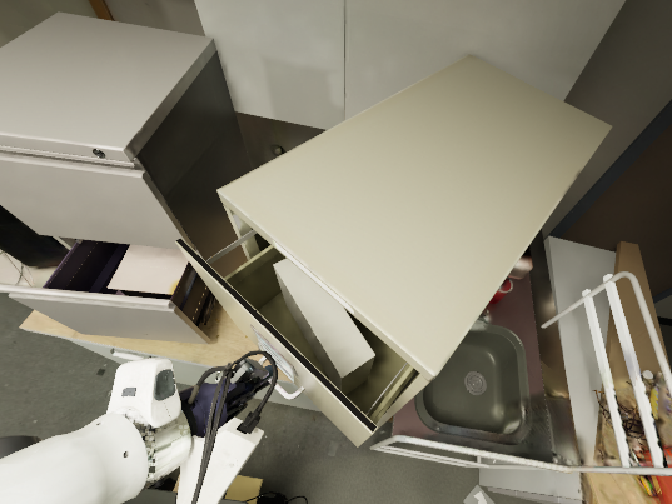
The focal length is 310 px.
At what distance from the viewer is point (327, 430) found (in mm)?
1748

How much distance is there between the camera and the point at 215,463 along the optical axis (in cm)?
36.4

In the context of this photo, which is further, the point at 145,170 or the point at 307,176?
the point at 145,170

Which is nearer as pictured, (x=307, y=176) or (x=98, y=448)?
(x=98, y=448)

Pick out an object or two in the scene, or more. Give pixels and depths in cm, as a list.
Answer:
- beige filing cabinet (471,160): 51.8 cm

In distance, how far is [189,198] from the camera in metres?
0.896

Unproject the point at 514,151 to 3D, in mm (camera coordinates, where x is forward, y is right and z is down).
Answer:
(533, 339, -187)

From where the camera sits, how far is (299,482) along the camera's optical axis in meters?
1.630

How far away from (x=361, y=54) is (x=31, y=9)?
127.0 centimetres

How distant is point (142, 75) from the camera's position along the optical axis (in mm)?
805

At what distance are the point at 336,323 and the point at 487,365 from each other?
1005 millimetres

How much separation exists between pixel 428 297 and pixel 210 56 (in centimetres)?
89.9

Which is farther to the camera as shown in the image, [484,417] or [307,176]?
[484,417]

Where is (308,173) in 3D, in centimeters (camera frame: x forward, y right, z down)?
(49.7, -3.1, -12.1)

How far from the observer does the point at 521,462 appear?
83.4cm

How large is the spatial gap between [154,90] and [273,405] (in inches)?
63.60

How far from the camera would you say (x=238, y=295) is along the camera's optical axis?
0.411m

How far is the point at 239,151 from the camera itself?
1.165 metres
